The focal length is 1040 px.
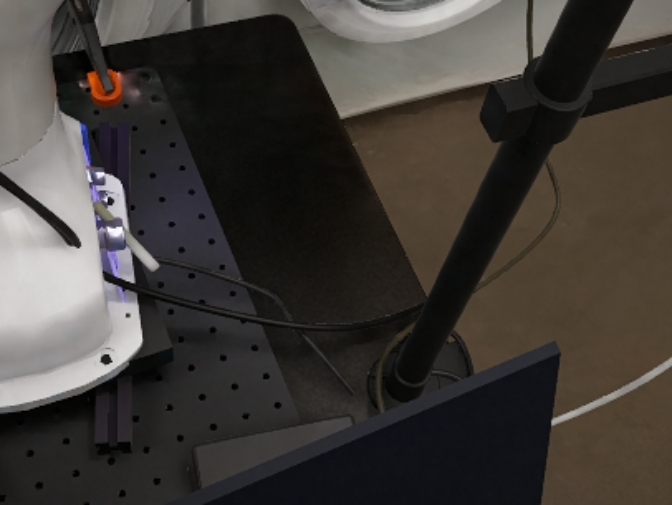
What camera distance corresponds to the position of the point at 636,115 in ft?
6.58

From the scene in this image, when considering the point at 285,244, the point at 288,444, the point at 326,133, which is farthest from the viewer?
the point at 326,133

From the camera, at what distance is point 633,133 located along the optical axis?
6.496 feet

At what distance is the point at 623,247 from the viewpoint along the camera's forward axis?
6.037 feet

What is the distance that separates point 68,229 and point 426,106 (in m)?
1.34

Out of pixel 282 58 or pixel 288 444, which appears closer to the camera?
pixel 288 444

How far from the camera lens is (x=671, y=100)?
2.04 m

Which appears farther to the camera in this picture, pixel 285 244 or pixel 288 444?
pixel 285 244

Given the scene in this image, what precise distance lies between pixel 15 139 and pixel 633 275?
137.9 cm

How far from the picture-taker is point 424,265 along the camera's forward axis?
177.0 cm

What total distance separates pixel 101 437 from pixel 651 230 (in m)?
1.36

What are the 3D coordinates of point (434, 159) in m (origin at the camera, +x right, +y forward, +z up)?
(0.180, 1.888, 0.169)

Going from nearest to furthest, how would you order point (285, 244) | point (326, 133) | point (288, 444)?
1. point (288, 444)
2. point (285, 244)
3. point (326, 133)

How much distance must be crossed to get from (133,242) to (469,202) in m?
1.17

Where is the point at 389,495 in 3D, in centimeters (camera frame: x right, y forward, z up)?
(2.3, 43.9, -10.4)

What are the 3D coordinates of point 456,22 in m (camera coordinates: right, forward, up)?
(0.183, 1.583, 0.351)

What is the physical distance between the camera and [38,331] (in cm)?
69.2

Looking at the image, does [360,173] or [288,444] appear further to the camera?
[360,173]

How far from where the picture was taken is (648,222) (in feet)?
6.15

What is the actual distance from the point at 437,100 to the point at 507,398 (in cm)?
156.6

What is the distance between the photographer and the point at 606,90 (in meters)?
0.50

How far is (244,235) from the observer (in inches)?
34.52

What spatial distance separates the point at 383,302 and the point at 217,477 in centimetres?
21.5
